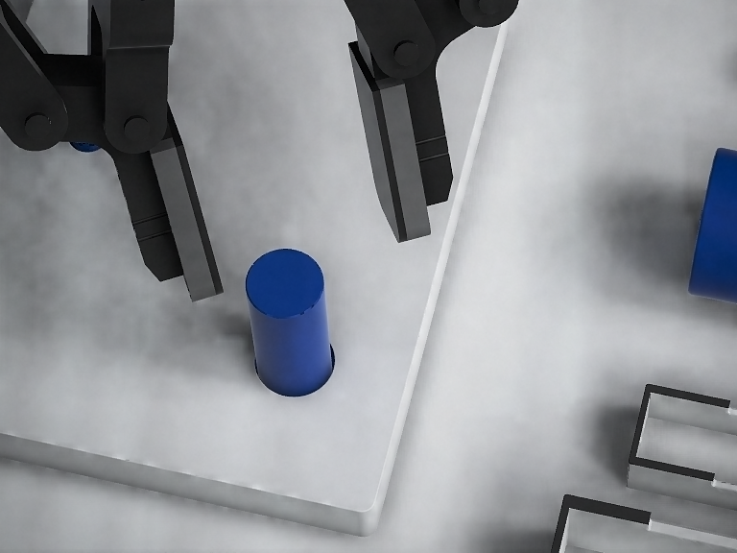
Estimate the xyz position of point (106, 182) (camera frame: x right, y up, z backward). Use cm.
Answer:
(-5.8, 2.1, -64.8)

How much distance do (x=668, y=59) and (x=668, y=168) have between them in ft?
0.095

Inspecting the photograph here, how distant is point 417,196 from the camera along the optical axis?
58.7 cm

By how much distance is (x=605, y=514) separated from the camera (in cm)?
60.1

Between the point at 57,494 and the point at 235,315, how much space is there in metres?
0.054

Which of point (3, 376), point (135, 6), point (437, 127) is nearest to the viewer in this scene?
point (135, 6)

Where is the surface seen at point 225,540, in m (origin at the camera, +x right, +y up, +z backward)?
(-0.030, -0.056, -0.623)

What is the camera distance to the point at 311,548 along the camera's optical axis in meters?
0.622

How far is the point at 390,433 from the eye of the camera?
0.618m

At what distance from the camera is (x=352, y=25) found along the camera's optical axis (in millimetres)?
665

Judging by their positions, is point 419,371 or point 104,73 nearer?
point 104,73

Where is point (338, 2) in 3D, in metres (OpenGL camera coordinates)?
(-0.007, 0.062, -0.668)

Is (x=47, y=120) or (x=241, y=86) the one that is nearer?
(x=47, y=120)

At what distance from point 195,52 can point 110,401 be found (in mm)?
88

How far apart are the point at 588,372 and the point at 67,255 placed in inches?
4.58

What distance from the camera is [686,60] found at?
674 millimetres

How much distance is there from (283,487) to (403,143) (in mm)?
82

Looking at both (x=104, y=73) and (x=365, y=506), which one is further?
(x=365, y=506)

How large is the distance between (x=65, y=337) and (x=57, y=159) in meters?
0.044

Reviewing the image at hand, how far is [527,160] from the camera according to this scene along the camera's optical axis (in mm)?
663

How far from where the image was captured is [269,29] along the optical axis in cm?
66.5

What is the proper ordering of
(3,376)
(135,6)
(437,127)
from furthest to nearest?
(3,376) → (437,127) → (135,6)

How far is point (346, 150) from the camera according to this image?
0.650 metres
